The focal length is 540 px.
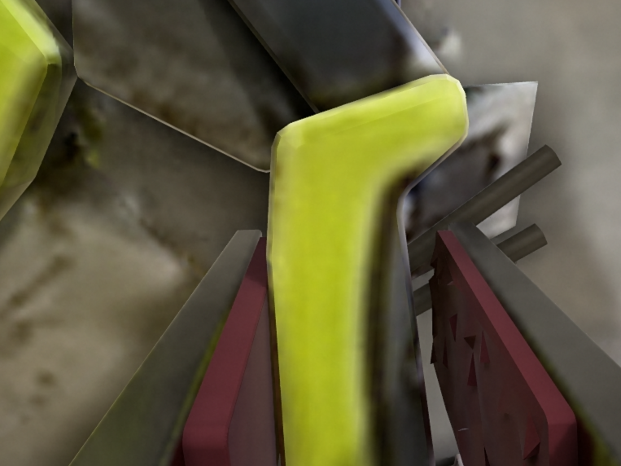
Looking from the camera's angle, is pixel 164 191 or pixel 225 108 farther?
pixel 164 191

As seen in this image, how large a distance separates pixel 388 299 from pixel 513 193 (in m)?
0.038

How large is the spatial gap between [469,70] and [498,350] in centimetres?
5.3

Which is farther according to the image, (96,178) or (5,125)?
(96,178)

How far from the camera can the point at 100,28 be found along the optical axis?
0.067 metres

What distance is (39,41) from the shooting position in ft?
0.228

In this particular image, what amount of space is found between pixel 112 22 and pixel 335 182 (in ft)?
0.113

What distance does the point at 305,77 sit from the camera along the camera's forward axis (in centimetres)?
6.2

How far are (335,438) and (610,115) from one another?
0.220ft

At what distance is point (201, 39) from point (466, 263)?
1.63 inches

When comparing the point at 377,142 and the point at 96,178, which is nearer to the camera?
the point at 377,142

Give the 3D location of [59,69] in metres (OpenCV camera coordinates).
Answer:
(-0.032, -0.021, 0.071)

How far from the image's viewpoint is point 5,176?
0.243 ft

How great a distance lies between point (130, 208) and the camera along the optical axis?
0.093 meters

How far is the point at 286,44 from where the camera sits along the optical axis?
2.41 inches

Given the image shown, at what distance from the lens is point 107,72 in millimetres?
68

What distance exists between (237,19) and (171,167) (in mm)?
32

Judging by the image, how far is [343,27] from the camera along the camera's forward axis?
6.0 centimetres

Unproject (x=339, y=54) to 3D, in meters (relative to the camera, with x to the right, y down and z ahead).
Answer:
(0.003, -0.020, 0.061)

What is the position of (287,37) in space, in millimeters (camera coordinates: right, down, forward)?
(-2, -22, 61)

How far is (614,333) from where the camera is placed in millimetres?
97
